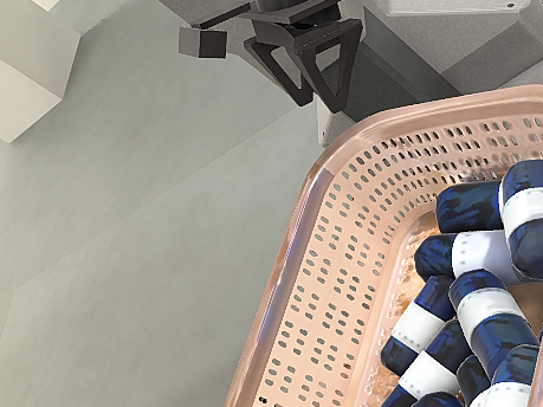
What's the depth to point (299, 111)? Tell me briefly. Looks like 262 centimetres.
How far is the banded roll at pixel (496, 327) from me, looking through this camera? Tell me briefly. The banded roll at pixel (496, 327) sits about 67 centimetres away.
How far does the camera sit from point (454, 72)? Tell me briefly. Maybe 164 centimetres.
Estimate the camera's range to point (263, 343). Tell me briefly. Estimated at 78 centimetres.
If I drew a straight line from the banded roll at pixel (496, 327) to point (390, 297), how long would it be? Tell me briefly. They're about 18 centimetres apart.
